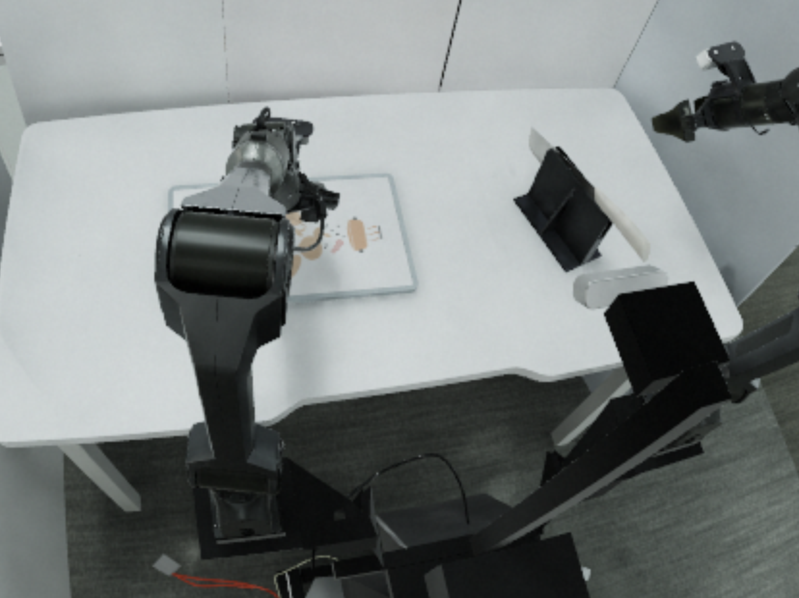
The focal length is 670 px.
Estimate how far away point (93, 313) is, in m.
0.90
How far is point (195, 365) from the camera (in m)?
0.46
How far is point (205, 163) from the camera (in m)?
1.09
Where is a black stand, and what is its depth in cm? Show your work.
Position in the image: (556, 203)
Endpoints: (536, 171), (599, 258)
Size in the image = √((599 - 536)² + (258 - 171)²) = 107 px
Real size ≈ 17.7 cm
Distance = focal length × real size / size in the image = 670 × 17.7 / 107 = 110.8 cm
